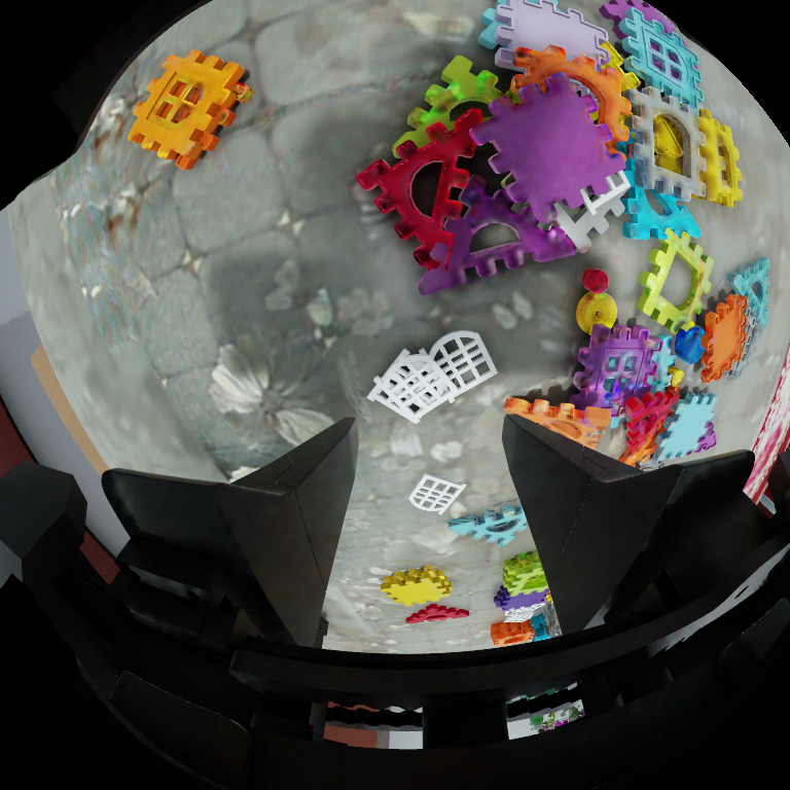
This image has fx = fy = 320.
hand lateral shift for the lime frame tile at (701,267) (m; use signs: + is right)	0.159
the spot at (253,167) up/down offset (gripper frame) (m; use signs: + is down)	-0.105
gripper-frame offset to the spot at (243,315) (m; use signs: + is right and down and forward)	-0.089, -0.034, 0.049
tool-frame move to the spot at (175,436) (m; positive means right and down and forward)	-0.166, 0.045, 0.058
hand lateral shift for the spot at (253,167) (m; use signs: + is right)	-0.077
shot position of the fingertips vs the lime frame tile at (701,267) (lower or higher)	lower
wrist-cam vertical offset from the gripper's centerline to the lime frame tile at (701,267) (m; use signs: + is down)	-0.076
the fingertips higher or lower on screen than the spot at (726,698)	higher
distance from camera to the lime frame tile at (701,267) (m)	0.112
